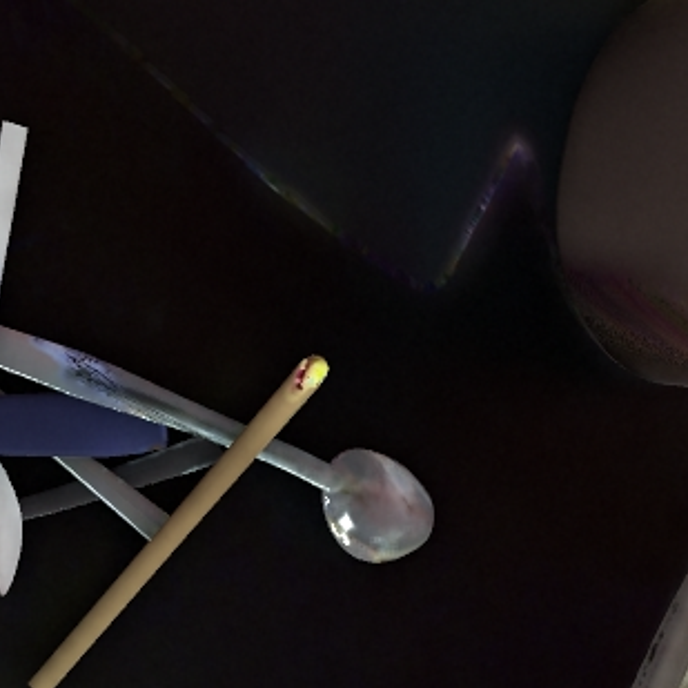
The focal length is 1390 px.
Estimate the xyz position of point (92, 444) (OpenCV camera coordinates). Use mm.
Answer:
(-77, 31, 420)

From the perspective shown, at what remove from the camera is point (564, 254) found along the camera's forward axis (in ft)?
1.749

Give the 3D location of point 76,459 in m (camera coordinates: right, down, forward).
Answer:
(-0.082, 0.036, 0.423)

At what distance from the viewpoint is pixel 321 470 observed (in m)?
0.458

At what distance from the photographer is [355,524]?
0.467 m

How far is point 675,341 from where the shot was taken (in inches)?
19.78

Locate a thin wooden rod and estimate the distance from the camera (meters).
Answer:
(266, 419), 0.437 meters

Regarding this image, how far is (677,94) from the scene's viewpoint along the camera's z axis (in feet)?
1.579

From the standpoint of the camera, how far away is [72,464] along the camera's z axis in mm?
422

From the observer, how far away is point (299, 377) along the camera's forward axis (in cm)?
44.2

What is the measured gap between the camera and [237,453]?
1.421 feet

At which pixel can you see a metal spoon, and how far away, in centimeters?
(388, 528), 47.9 centimeters
